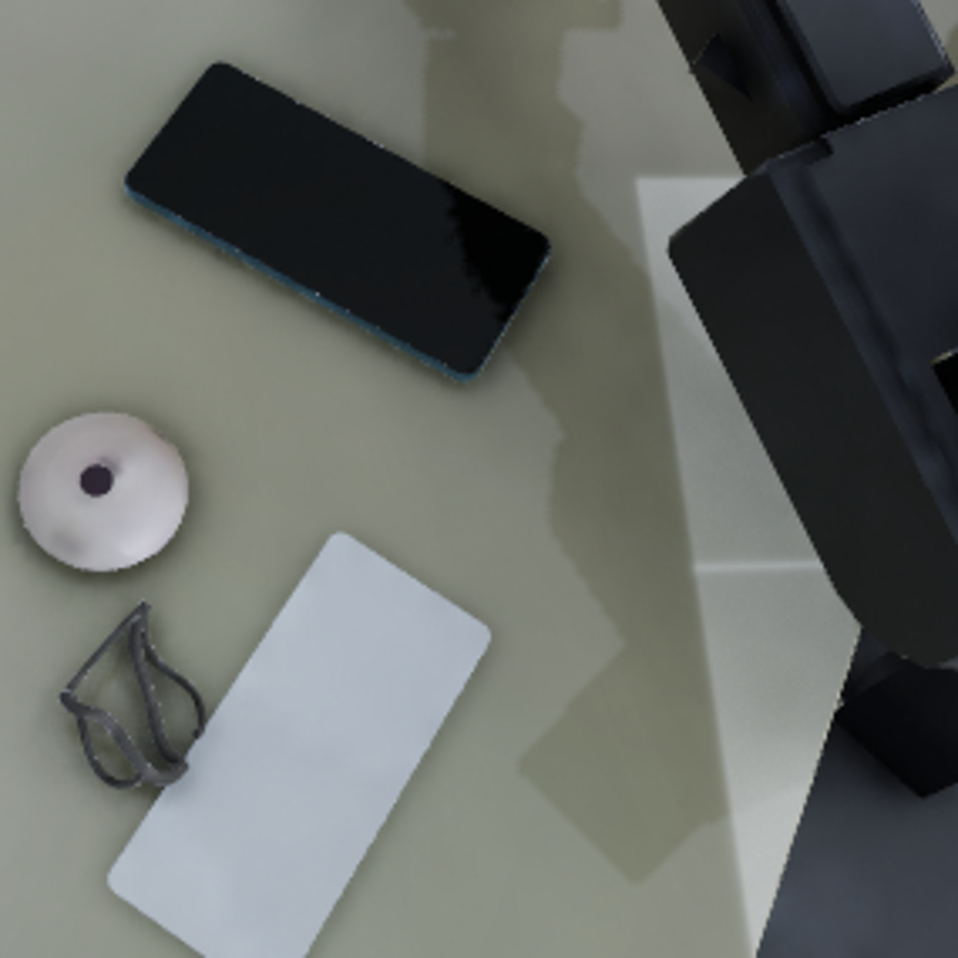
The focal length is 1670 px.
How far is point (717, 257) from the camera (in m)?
0.553
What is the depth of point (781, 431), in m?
0.556
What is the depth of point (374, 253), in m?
0.665
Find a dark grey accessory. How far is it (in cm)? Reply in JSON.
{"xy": [139, 626], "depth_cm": 58.4}
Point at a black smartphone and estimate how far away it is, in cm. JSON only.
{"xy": [216, 169], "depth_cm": 67.4}
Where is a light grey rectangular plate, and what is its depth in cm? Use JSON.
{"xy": [300, 784], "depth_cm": 57.9}
